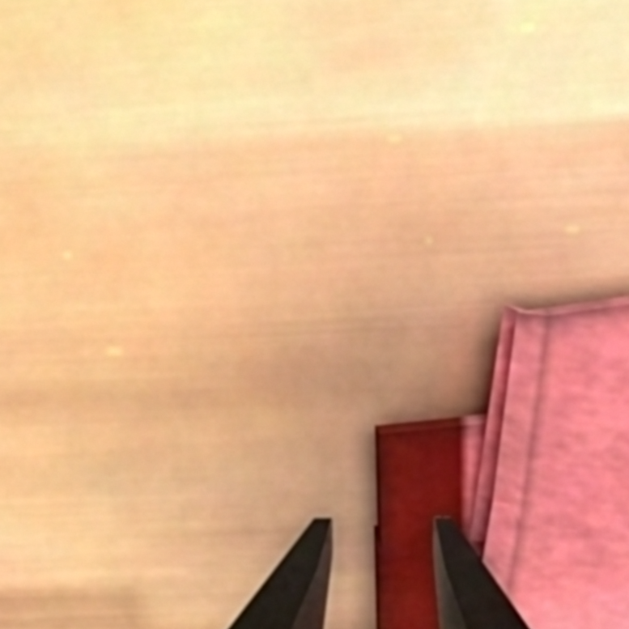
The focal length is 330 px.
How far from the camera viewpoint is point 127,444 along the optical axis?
0.112m

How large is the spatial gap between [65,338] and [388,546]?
0.330ft

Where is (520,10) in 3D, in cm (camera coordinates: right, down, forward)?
(4.8, -7.1, 5.5)

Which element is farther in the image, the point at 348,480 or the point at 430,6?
the point at 348,480

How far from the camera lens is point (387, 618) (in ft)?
0.327

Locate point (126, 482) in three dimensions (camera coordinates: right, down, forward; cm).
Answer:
(-4.5, 4.2, 11.5)

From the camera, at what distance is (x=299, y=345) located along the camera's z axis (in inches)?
3.61

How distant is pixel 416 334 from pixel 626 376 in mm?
47

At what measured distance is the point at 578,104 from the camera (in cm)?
5.7

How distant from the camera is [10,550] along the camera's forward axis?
13.1 centimetres

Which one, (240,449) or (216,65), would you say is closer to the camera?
(216,65)

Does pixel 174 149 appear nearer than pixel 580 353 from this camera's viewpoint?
No

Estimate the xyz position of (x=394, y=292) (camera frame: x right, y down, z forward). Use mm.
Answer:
(23, -7, 81)

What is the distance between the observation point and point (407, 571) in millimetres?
94

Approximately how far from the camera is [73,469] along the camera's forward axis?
11.8cm

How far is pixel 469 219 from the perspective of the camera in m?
0.071

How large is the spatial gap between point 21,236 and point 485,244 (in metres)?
0.119

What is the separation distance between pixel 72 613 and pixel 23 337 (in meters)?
0.082

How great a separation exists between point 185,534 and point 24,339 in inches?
2.70

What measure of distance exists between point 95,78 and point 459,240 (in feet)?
0.322

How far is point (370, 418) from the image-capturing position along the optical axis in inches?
3.61
